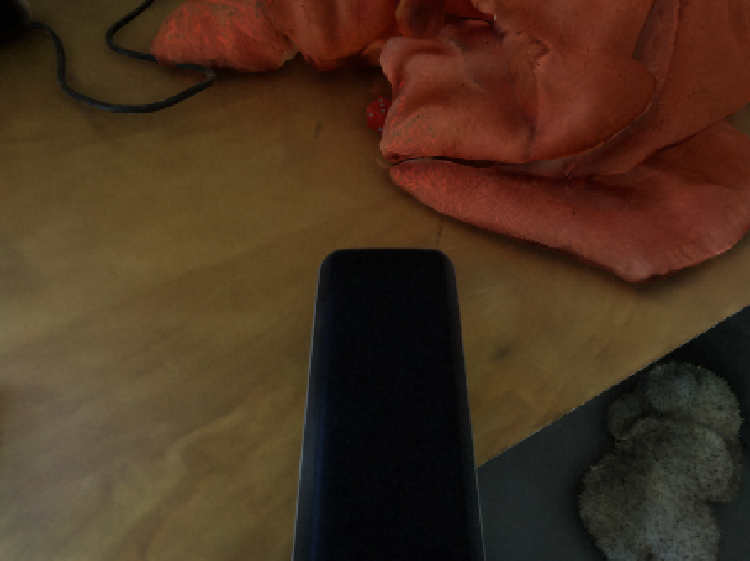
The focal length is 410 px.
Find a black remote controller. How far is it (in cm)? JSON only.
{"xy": [409, 531], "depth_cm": 9.0}
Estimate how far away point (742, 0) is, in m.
0.236
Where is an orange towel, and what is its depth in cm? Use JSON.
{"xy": [607, 9], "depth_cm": 19.1}
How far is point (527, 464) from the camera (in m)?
0.373
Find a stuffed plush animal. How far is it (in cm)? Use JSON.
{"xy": [644, 538], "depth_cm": 31.1}
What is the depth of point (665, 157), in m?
0.245
